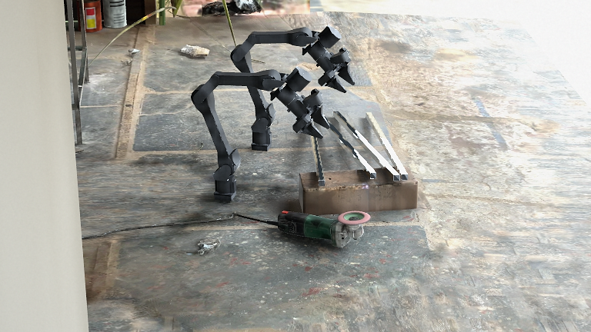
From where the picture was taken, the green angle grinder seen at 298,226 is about 4.20 meters away.
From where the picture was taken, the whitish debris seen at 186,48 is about 6.00 meters away.
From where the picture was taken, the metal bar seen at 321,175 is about 4.36 meters away.
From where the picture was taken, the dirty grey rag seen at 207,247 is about 4.15 meters away.
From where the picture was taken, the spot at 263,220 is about 4.31 meters away.
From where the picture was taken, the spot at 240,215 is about 4.35 meters away.
